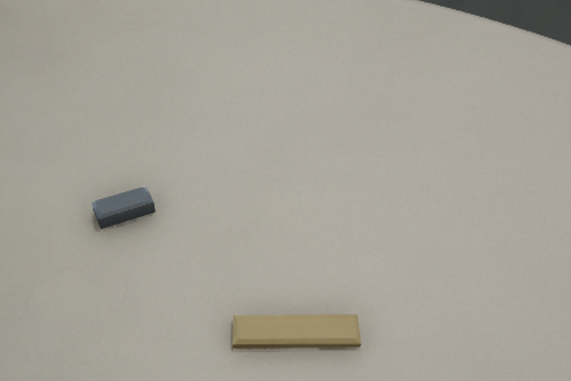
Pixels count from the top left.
1. Would a 1 inch slot accommodate the flat tan block at column 328, row 337 widthwise?
a) Yes
b) No
a
2. How far from the camera would you say the flat tan block at column 328, row 337 is?
a) 8 inches
b) 4 inches
a
